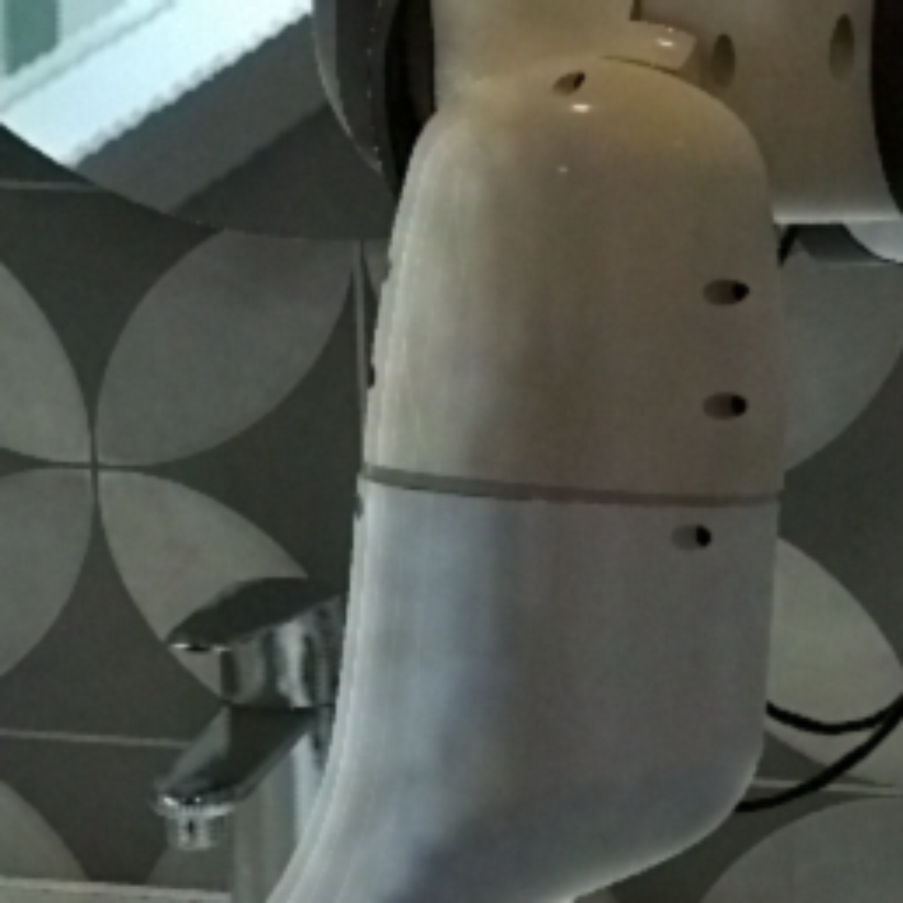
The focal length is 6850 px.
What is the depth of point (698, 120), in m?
1.745
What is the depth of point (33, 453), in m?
2.676
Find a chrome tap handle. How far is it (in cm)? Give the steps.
Position in the image: (288, 649)
Edges: (255, 578), (255, 706)
Span in pixels = 706 − 578 = 128 px
Physical span ≈ 5.1 cm
Distance from the camera = focal length × physical span / span in pixels = 6850 × 5.1 / 128 = 272.9 cm
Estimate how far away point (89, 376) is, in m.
2.660
